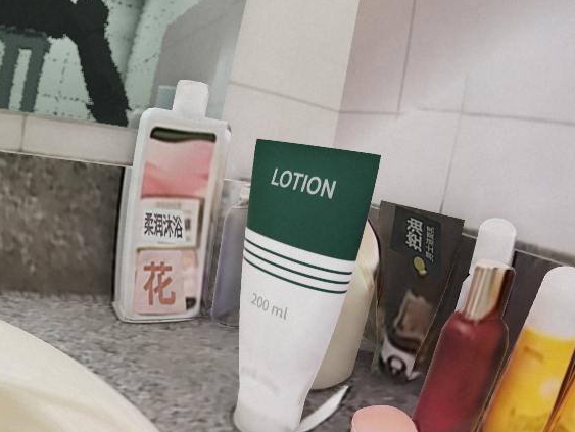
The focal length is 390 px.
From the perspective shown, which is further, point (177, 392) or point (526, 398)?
point (177, 392)

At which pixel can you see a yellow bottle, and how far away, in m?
(534, 390), 0.209 m

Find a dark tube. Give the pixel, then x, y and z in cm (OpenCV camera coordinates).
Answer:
(419, 268), at (11.2, 4.5, 31.7)

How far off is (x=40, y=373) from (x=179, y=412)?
108 mm

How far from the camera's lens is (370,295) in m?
0.32

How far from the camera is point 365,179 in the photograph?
0.21 m

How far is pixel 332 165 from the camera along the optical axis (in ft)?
0.72

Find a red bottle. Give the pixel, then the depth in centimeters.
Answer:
[465, 333], 23.4 centimeters

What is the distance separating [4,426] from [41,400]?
0.162ft

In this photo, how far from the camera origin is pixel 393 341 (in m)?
0.33

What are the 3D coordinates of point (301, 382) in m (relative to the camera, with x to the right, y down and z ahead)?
(0.008, 0.105, 0.230)

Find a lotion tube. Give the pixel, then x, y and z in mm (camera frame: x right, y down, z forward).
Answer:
(283, 230), at (-2, 8, 229)

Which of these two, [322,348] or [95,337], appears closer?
[322,348]

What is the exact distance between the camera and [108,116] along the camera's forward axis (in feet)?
1.21

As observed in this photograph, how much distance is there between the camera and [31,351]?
0.806ft

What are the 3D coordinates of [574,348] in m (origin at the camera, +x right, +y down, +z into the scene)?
(0.192, 0.094, 0.202)

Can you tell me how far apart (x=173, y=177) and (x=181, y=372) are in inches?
6.97

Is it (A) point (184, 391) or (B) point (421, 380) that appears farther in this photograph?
(B) point (421, 380)

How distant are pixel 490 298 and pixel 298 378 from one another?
0.14 meters

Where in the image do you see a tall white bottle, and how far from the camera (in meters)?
(161, 255), 0.367 meters

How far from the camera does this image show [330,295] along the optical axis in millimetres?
216

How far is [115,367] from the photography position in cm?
28.1
